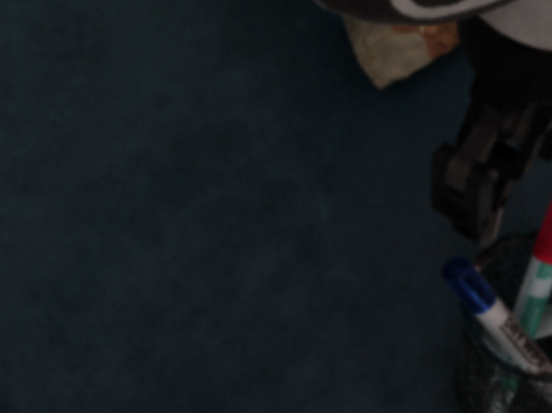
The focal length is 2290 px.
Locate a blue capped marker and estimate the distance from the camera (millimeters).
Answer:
[501, 317], 1170 millimeters

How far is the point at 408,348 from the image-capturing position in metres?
1.269

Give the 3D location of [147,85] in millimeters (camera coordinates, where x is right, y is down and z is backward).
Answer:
(-76, -72, -1357)

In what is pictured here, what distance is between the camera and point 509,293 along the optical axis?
1.288 metres

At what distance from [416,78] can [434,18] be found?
20.32 inches

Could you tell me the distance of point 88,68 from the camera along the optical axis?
1364 mm

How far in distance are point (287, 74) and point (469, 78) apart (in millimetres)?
107

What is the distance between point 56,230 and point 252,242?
112mm

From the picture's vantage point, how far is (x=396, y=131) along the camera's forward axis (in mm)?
1343

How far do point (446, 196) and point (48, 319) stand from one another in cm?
33.6

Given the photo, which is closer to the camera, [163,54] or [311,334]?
[311,334]

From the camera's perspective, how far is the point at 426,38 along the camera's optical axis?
1.361m

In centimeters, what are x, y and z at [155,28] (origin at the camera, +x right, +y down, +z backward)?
(-7.3, -10.7, -137.9)

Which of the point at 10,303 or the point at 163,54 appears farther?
the point at 163,54

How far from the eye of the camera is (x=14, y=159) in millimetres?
1330

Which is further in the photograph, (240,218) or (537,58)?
(240,218)

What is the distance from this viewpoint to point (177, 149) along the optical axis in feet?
4.379

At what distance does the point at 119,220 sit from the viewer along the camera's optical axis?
4.296ft
